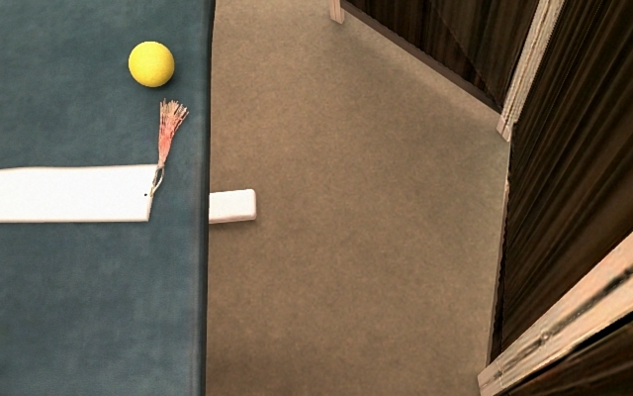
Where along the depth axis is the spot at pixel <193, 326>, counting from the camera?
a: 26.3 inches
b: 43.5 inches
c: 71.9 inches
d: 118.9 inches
a
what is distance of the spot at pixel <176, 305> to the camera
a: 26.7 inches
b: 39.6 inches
a
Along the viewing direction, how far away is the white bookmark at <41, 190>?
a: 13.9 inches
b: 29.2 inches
b
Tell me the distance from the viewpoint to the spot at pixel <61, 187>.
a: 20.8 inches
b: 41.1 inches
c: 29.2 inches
c
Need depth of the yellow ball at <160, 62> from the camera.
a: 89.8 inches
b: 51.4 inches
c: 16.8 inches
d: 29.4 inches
d
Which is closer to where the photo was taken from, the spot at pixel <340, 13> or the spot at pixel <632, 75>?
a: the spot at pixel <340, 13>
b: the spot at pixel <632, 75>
b
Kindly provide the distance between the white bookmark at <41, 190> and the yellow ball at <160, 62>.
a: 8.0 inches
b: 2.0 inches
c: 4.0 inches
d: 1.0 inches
a
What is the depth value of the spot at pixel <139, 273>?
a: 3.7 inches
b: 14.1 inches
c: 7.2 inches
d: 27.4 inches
d
